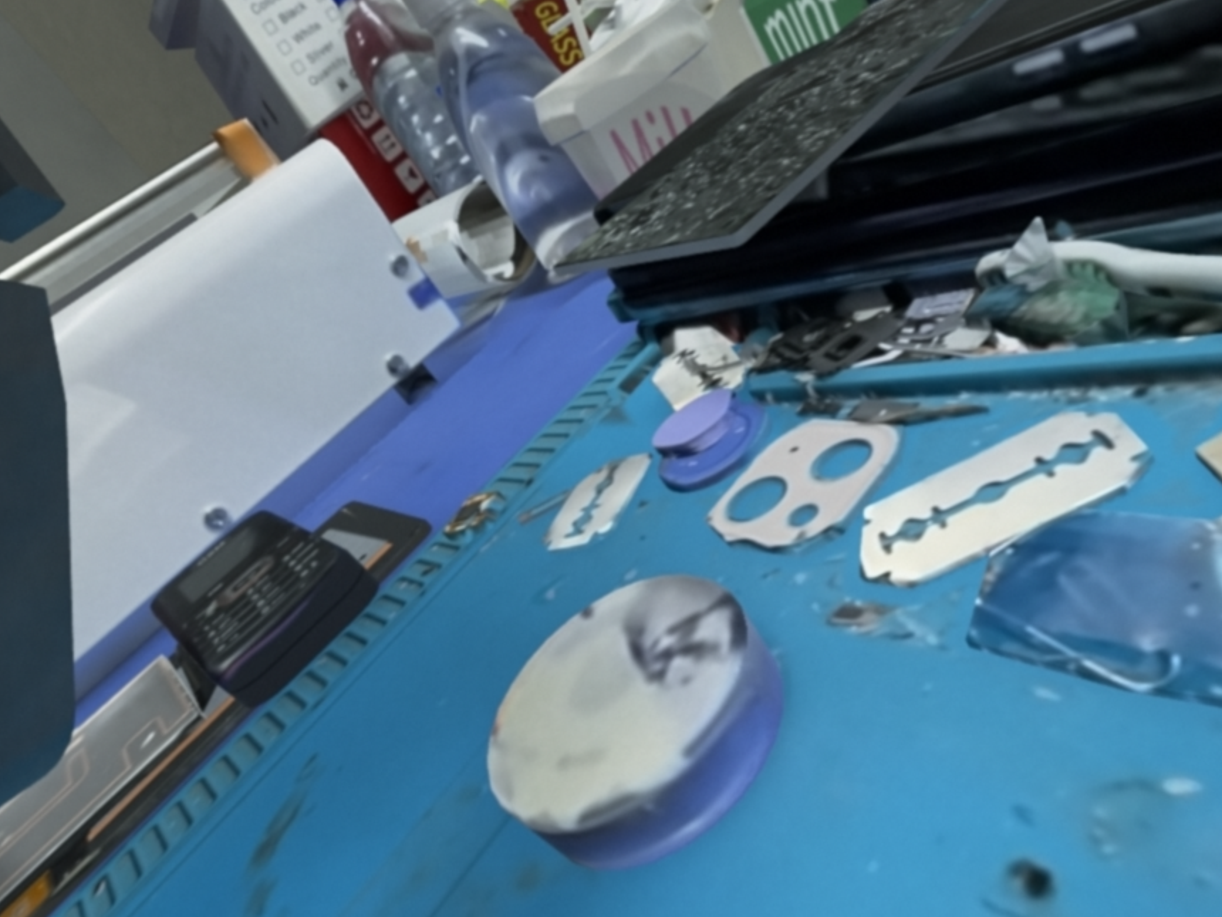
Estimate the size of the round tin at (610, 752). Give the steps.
Real size ~ 4.2 cm
Edge pixels: (532, 831), (747, 616)
Apparent size = sqrt((747 - 532)**2 + (831 - 616)**2) = 304 px
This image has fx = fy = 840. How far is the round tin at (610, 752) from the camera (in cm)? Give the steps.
Distance = focal length * real size / apparent size = 840 * 4.2 / 304 = 11.6 cm
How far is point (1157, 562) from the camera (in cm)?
11.0
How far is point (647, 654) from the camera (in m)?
0.130
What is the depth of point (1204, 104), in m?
0.144
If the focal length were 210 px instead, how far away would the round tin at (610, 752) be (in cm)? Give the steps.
Distance = focal length * real size / apparent size = 210 * 4.2 / 304 = 2.9 cm
